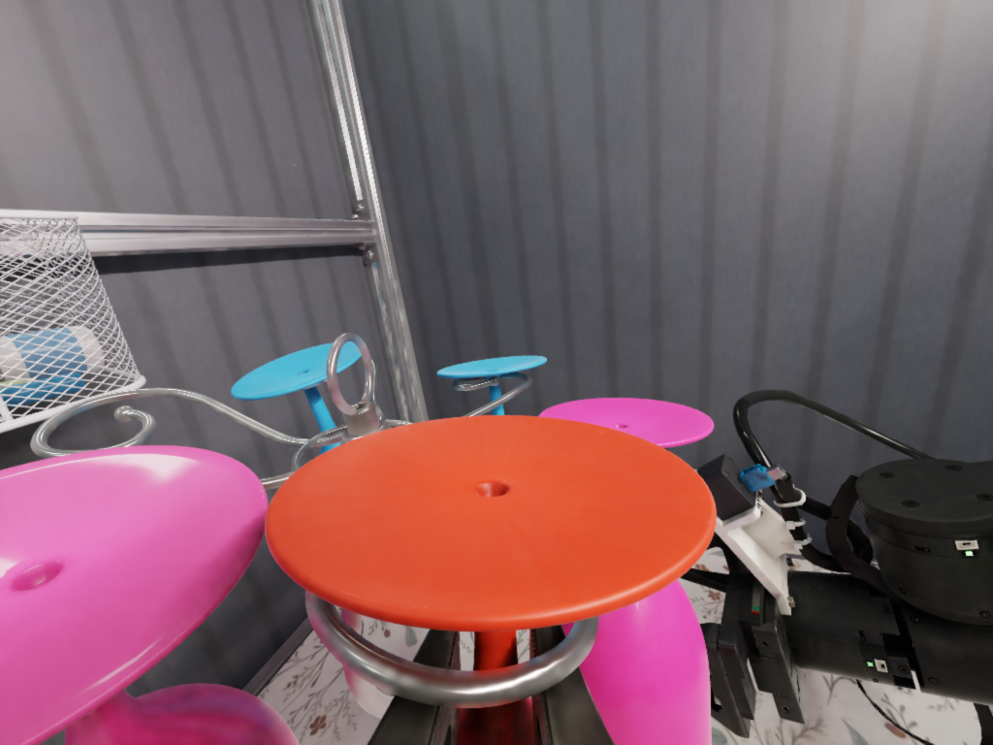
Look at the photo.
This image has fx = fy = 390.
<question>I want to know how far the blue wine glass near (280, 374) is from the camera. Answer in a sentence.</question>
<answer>It's 241 mm away.</answer>
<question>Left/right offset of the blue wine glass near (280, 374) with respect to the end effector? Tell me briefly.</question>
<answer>About 135 mm left, I think.</answer>
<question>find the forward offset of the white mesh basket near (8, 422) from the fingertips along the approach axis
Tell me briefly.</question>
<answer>Estimated 100 mm.</answer>
